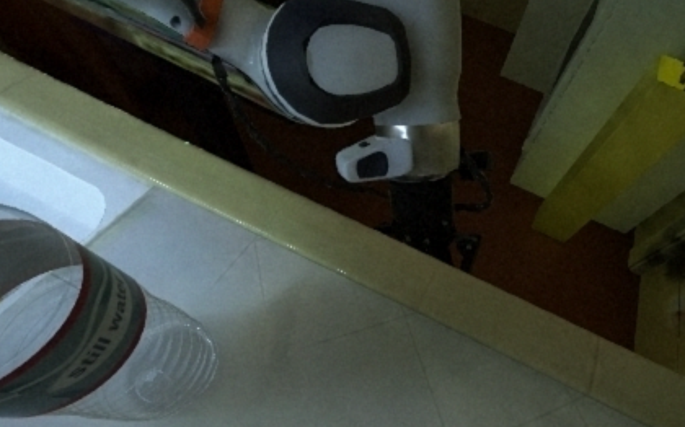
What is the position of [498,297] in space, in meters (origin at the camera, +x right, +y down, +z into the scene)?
(0.142, 0.075, 0.251)

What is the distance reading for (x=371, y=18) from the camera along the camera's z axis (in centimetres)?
25.0

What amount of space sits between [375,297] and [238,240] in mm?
135

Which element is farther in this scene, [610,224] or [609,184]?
[610,224]

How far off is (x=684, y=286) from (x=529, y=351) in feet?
4.290

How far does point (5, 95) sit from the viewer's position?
0.419 meters

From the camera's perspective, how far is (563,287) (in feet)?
3.798

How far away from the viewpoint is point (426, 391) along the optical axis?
0.220 meters

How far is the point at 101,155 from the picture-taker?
0.371 metres

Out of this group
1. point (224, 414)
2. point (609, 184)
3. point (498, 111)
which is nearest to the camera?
point (224, 414)

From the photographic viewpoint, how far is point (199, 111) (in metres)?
0.812

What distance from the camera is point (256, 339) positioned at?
25.7 cm

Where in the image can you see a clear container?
(97, 338)

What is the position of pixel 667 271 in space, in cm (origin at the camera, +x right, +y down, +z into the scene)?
(132.3, 22.6, 100.2)

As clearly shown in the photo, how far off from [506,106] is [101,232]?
6.762ft

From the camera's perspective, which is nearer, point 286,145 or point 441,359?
point 441,359

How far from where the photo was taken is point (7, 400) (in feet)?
0.428

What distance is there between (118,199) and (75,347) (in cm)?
27.0
